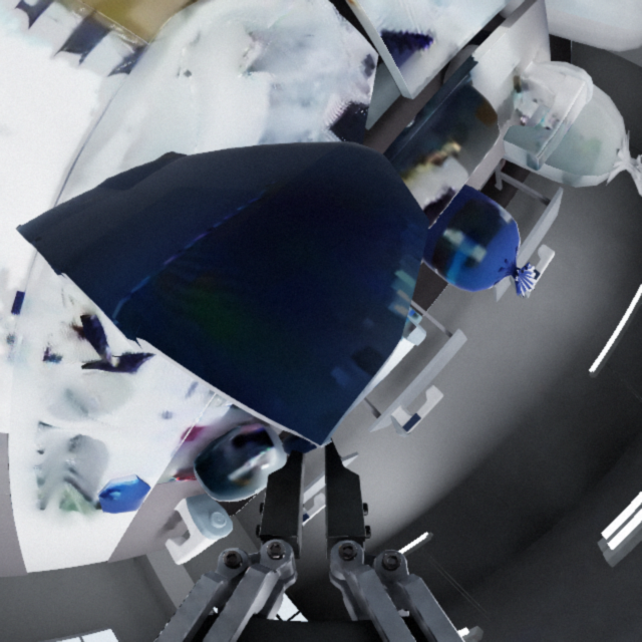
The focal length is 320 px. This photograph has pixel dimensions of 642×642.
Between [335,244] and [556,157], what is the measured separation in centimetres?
176.2

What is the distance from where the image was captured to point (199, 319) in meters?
0.127

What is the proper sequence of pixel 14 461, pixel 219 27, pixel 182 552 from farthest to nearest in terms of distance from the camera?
pixel 182 552, pixel 14 461, pixel 219 27

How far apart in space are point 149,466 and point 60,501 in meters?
0.462

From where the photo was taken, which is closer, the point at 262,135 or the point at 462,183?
the point at 262,135

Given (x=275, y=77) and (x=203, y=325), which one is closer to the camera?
(x=203, y=325)

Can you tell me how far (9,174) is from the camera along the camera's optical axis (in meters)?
0.230

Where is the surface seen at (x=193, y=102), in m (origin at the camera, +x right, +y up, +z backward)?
(-0.176, 0.301, -0.337)

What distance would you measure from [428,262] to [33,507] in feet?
5.022

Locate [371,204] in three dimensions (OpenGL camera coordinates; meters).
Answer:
(0.029, 0.068, -0.173)

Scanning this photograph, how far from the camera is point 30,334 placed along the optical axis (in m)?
0.381

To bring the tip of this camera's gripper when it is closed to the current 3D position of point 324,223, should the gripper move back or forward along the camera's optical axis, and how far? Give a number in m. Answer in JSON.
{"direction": "forward", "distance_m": 0.019}

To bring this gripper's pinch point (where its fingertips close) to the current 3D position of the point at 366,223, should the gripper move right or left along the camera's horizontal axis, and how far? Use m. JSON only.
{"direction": "right", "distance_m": 0.027}

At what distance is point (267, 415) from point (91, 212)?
10.17 inches

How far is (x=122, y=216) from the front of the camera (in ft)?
0.658

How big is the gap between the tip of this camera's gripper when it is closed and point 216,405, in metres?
0.811

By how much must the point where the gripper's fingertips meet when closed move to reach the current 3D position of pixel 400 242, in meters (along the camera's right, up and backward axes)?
(0.043, 0.091, -0.012)

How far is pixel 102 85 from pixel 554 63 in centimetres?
131.4

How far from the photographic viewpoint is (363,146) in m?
0.232

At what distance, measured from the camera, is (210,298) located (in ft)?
0.438

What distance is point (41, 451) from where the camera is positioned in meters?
0.518

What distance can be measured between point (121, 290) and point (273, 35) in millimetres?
496

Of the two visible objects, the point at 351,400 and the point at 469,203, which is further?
the point at 469,203

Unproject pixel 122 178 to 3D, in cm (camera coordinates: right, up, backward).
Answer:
(-23.5, 16.9, -29.6)

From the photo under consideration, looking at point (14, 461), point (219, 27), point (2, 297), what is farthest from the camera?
point (14, 461)

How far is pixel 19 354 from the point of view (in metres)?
0.379

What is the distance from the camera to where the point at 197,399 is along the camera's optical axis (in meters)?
0.806
